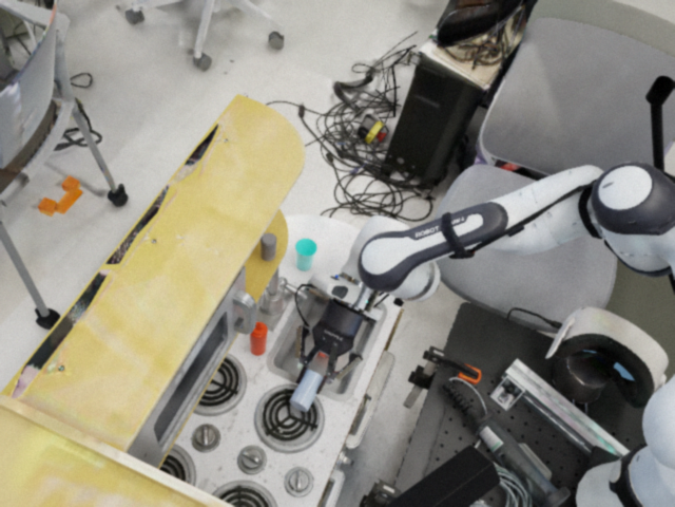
Report the point-to-point distance between the chair at 29,118 and point 344,164. In m, please. Just the number. 1.17
Report the point-to-point distance between the light blue cup at 306,399 and the red squeeze bottle at 259,340. In m, please. Just the number. 0.15
Report the point-to-point distance between point 90,86 and point 102,202. In m, please. Just the number. 0.58
Report the point-to-point distance between point 172,255 and point 305,80. In m, please. Just the number. 1.84
